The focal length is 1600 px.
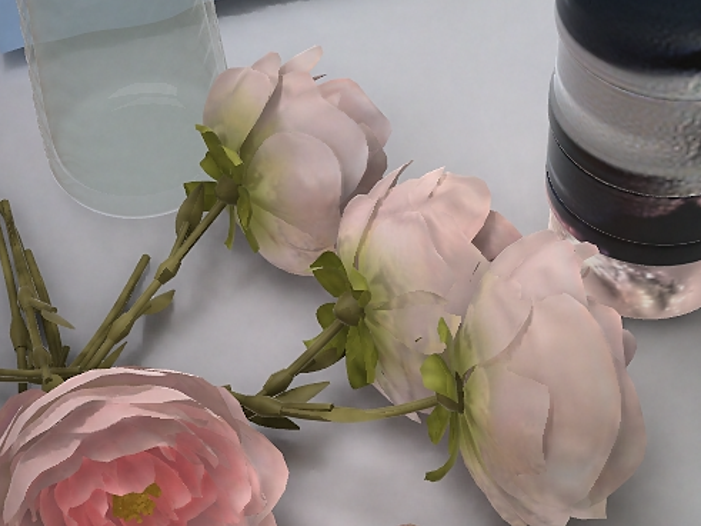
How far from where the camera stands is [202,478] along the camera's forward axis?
478 millimetres

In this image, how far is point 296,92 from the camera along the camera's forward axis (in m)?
0.555

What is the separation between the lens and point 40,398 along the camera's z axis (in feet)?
1.528

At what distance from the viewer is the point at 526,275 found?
484mm

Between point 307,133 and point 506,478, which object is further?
point 307,133

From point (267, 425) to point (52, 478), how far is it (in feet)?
0.307

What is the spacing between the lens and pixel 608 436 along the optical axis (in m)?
0.469

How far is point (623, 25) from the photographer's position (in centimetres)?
47.1

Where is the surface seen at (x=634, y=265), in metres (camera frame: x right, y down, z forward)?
(0.097, 0.001, 0.549)

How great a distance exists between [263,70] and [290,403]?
0.413ft

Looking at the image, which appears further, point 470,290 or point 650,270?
point 650,270

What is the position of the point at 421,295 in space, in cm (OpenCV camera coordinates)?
(2.2, 1.0, 50.3)

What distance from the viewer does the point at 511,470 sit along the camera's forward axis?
485 millimetres

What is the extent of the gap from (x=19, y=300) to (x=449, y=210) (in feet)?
0.537

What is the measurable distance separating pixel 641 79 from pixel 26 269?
23.7 centimetres

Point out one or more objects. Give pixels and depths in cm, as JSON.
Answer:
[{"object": "pink flower", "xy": [286, 149], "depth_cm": 54.5}]

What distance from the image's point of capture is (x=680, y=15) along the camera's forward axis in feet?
1.514

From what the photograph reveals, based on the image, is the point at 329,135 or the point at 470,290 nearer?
the point at 470,290
